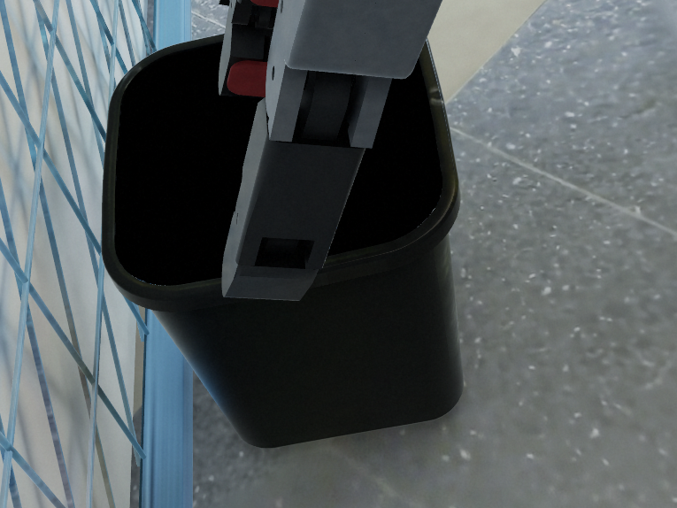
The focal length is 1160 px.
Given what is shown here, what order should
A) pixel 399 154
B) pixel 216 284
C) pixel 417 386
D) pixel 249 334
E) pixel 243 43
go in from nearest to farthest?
pixel 243 43 → pixel 216 284 → pixel 249 334 → pixel 417 386 → pixel 399 154

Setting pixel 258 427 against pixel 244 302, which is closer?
pixel 244 302

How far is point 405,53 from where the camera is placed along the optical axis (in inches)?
15.86

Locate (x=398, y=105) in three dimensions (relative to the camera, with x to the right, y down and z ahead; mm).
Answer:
(43, -107, 836)

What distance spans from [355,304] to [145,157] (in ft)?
0.649

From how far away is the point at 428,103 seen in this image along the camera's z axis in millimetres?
721

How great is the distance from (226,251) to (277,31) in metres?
0.152

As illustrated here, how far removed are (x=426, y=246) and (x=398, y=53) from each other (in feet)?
0.879

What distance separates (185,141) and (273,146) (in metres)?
0.401

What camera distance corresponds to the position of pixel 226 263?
0.569 metres

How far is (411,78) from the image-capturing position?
2.613 feet

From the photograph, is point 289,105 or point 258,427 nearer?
point 289,105

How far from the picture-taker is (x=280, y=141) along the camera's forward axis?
1.491 ft

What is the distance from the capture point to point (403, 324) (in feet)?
2.402

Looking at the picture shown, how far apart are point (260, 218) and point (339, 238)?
45.2 centimetres

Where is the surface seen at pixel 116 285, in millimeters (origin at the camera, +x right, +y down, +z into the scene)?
(-132, 19, 686)

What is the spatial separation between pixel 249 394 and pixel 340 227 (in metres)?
0.202

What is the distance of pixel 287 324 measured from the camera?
2.345 ft

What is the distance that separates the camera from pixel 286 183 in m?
0.477

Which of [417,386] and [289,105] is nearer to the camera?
[289,105]

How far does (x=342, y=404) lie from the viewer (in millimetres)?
809

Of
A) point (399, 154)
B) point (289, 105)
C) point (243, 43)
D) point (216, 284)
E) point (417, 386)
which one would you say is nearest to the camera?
point (289, 105)

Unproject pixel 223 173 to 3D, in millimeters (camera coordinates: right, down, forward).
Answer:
(-88, -61, 882)
